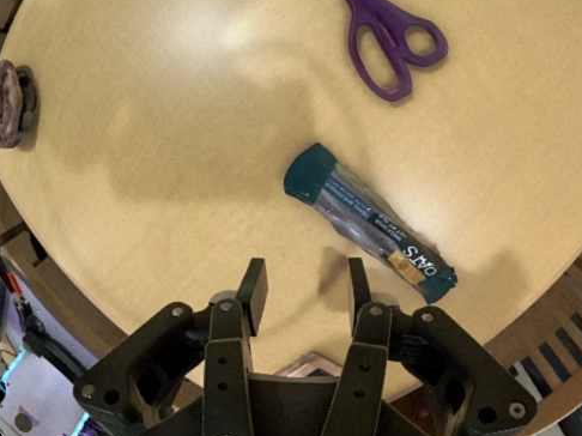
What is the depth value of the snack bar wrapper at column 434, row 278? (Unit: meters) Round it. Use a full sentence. The distance between the lens and the snack bar wrapper at column 434, row 278 is 0.19m.
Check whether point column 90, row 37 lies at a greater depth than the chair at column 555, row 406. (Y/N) N
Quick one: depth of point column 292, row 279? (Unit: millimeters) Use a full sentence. Point column 292, row 279 appears at a camera distance of 237mm.
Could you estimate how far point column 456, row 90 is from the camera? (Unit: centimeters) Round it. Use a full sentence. Measured from the camera, point column 456, row 90 is 16cm away.
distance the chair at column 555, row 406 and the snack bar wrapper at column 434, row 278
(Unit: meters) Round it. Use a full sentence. In the real scene, the chair at column 555, row 406 and the snack bar wrapper at column 434, row 278 are separated by 0.45m, point to point.
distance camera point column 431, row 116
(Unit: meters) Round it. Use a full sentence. Point column 431, row 116 appears at a camera distance of 0.17m.
